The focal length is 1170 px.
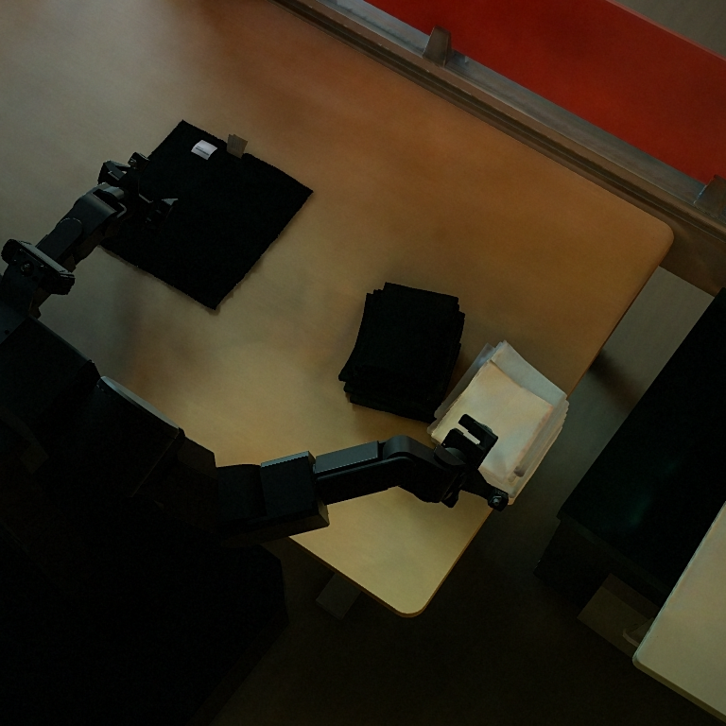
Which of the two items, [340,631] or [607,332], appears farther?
[340,631]

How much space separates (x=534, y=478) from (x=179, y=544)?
86.4 cm

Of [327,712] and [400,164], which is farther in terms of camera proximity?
[327,712]

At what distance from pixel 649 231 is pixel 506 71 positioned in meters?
0.413

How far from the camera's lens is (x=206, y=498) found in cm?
161.7

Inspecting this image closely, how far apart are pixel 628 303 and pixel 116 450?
109.2cm

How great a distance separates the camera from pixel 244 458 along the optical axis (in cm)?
200.6

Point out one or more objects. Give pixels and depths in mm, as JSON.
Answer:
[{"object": "folded black towel", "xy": [390, 339], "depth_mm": 1993}, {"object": "folded white towel", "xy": [556, 419], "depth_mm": 1961}]

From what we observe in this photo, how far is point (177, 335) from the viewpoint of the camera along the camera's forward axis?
2105 millimetres

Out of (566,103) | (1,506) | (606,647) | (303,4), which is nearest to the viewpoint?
(1,506)

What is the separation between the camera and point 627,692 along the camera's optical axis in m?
2.569

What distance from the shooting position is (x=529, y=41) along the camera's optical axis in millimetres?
2141

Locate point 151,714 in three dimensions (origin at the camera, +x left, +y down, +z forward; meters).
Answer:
(0.418, 0.695, 2.309)

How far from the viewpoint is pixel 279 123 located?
2.303 m

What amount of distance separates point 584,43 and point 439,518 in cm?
87.3

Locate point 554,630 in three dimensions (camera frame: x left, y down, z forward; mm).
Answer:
(-431, 601, 2626)

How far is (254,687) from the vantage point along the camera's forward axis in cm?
256.6

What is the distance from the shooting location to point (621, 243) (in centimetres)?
219.4
